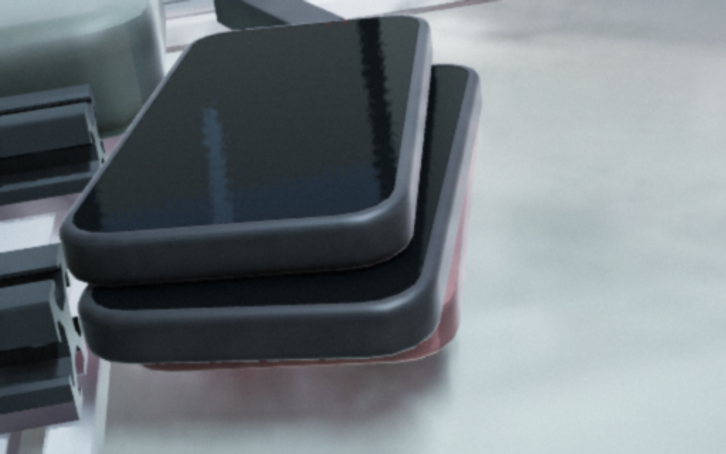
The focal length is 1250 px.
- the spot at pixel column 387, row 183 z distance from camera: 0.261m
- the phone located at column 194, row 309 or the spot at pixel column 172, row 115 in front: the phone located at column 194, row 309
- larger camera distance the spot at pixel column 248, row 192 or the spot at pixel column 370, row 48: the spot at pixel column 370, row 48
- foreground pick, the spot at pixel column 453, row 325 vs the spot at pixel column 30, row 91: the spot at pixel column 453, row 325
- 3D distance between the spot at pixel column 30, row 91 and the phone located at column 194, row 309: 0.178m
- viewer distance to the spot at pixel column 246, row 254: 0.252m
